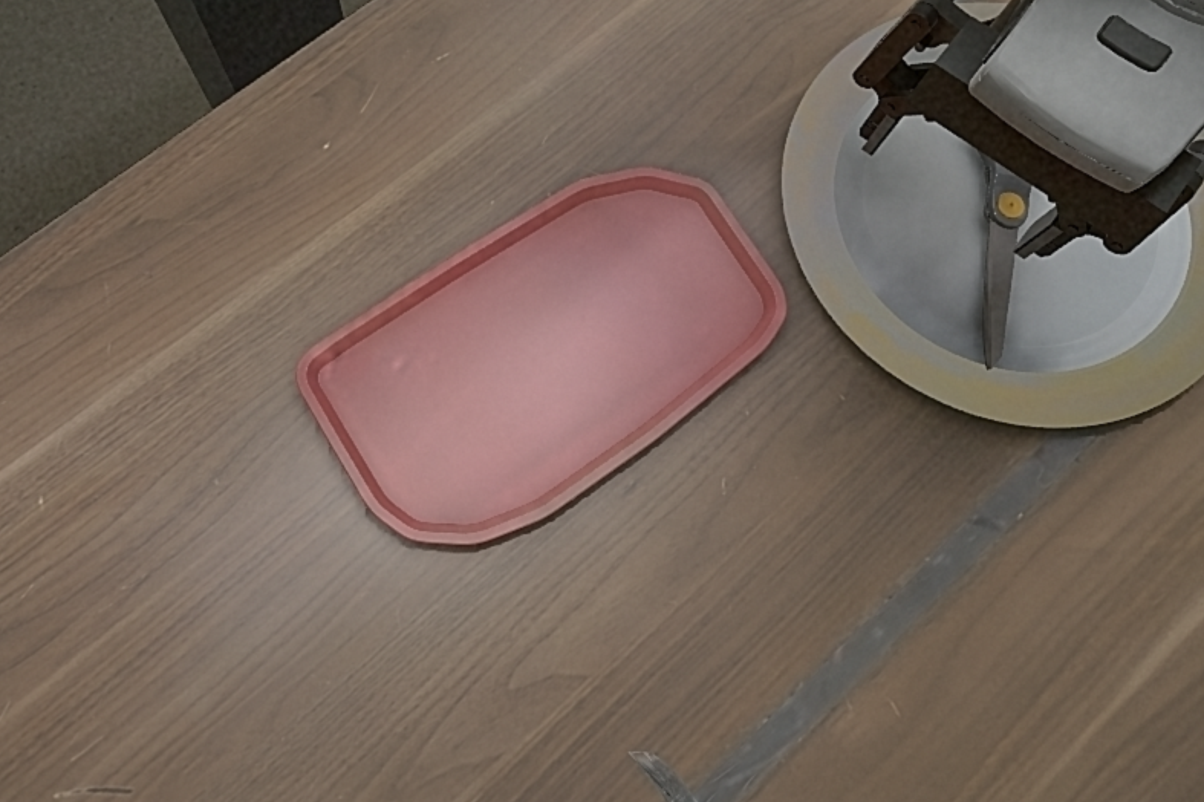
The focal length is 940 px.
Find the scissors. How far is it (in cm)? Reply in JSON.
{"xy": [1004, 187], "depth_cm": 53.1}
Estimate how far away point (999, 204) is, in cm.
52.7
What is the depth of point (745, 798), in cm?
45.6
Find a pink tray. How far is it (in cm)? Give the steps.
Pixel: (464, 394)
Edges: (352, 480), (744, 229)
Size in pixels = √((744 − 352)² + (480 − 229)²) = 465 px
Real size ≈ 25.9 cm
Depth = focal length × real size / size in pixels = 940 × 25.9 / 465 = 52.4 cm
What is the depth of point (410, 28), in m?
0.587
